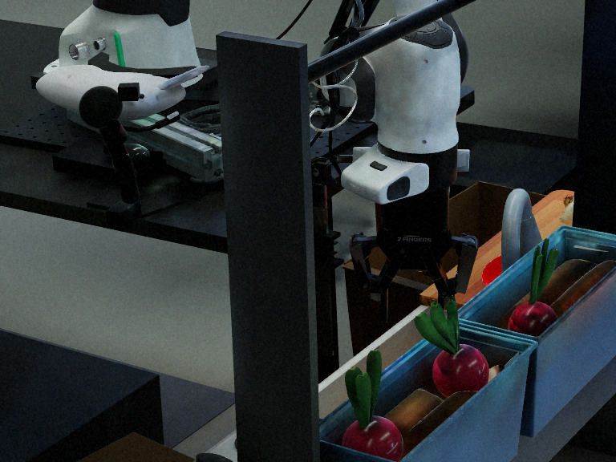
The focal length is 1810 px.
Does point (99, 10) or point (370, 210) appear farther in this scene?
point (370, 210)

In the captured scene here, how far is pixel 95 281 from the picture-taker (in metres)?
3.70

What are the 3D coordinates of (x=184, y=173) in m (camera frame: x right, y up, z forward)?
(-0.155, 0.072, 2.270)

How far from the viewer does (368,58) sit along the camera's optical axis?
76.05 inches

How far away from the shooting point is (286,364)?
1473 mm

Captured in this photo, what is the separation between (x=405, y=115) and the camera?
74.96 inches

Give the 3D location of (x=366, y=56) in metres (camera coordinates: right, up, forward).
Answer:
(0.062, 0.187, 1.935)

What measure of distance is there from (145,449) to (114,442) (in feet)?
0.18

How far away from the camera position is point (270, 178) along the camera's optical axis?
140.8 cm

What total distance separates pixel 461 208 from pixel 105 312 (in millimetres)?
847

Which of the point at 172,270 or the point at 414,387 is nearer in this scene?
the point at 414,387

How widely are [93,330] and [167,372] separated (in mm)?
246

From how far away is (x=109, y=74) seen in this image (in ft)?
7.13

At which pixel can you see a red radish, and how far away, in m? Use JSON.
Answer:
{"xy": [532, 314], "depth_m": 1.798}

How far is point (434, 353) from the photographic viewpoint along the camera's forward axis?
175.0cm

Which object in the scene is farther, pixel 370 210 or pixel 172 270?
pixel 370 210

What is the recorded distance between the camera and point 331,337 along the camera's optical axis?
2.26 metres

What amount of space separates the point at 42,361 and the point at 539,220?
0.99m
